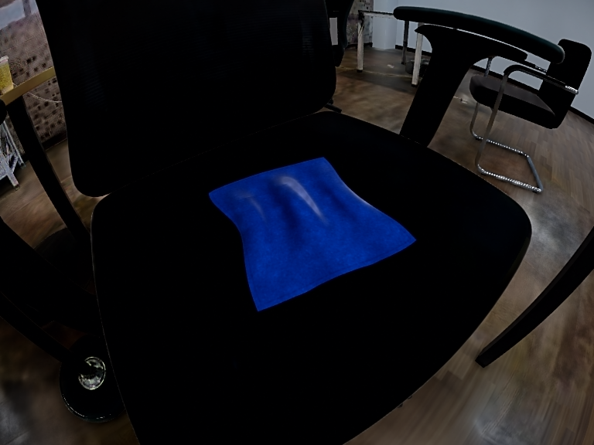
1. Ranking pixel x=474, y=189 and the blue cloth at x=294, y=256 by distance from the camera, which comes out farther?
pixel x=474, y=189
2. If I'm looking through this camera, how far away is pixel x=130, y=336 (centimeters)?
about 20.3 cm
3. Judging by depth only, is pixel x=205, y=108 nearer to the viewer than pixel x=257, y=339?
no
